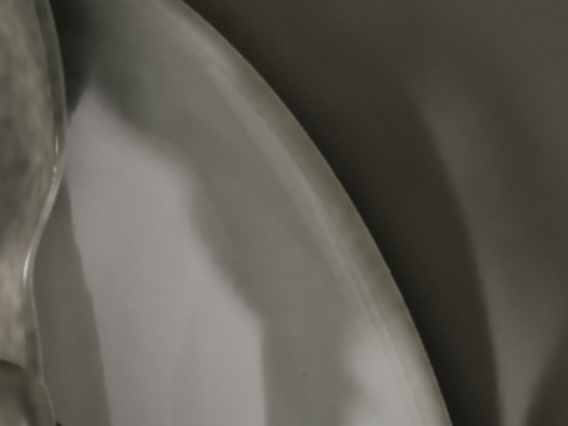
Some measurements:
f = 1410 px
From where this photo was taken, how far away is the point at column 213, row 324? (Unit: cm)
16.3 cm.

How long would a straight line from the point at column 508, row 350 to the point at column 302, row 357 be? (Unit: cm)
2.3 cm.

Say the depth of the point at column 122, row 189. (Unit: cm)
17.0 cm.

Camera-to-point at column 217, row 190 range? (Unit: cm)
15.3 cm.

How far off is the point at column 503, row 422 from the point at column 213, row 257? (Unit: cm)
3.9 cm.

Could you estimate how far the point at column 213, row 257 is from the camera? (Unit: cm)
15.9 cm.

Report the depth value at the point at column 508, row 350. (Unit: cm)
13.8 cm.

Is the point at column 503, row 422 less than 20 cm away from where the picture was taken? (Y/N)
Y.

